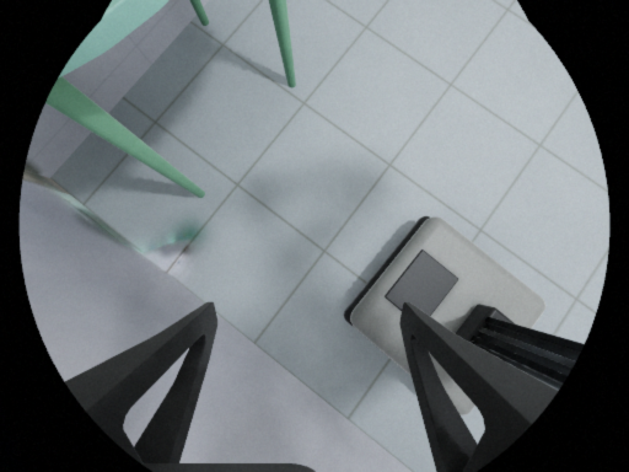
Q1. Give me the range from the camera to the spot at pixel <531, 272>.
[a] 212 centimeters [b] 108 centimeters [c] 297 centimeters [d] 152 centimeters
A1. [b] 108 centimeters

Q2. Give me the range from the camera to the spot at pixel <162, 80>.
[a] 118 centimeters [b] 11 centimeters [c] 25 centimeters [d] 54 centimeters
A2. [a] 118 centimeters

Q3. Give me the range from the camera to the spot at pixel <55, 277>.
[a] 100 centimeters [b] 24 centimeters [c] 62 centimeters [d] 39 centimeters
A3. [c] 62 centimeters

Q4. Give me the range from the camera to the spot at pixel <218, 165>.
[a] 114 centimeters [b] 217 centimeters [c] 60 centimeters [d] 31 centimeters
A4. [a] 114 centimeters

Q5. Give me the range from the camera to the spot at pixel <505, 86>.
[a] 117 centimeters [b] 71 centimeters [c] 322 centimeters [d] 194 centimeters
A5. [a] 117 centimeters

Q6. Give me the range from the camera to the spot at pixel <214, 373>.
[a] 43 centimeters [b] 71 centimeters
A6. [b] 71 centimeters

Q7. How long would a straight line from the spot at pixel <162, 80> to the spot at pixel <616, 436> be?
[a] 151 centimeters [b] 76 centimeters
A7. [a] 151 centimeters

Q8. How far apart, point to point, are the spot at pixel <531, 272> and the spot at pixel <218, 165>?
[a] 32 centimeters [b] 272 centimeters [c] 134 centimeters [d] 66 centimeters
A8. [c] 134 centimeters

